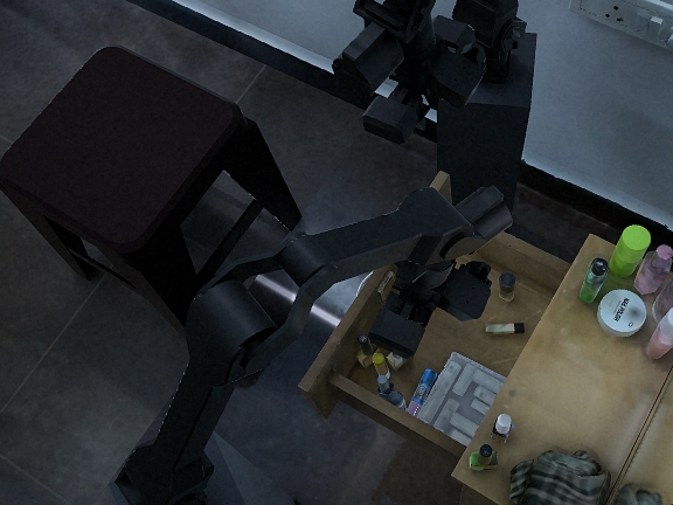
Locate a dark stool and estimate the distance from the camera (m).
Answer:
(87, 147), 1.439 m

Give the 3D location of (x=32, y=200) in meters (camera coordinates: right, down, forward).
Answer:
(-0.534, -0.091, 1.417)

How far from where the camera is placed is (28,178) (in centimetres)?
142.6

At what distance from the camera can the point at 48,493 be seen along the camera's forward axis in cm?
164.5

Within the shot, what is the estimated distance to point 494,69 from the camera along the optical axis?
115.0 cm

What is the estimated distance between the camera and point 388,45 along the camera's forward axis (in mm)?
871

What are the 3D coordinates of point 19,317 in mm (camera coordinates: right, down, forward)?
(-715, 146, 1820)

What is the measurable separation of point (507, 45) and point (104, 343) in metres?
1.121

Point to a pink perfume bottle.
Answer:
[644, 281]

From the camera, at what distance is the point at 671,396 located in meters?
0.842

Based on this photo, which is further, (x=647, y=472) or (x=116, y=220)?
(x=116, y=220)

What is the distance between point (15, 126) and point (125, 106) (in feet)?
2.369

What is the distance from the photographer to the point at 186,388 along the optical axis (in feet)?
2.491

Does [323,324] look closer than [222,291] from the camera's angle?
No

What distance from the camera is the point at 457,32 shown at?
995mm

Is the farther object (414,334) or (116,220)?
(116,220)

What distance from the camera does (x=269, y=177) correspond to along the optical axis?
161.7cm

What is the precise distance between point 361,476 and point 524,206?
69.7 centimetres

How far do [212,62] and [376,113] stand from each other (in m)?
1.200
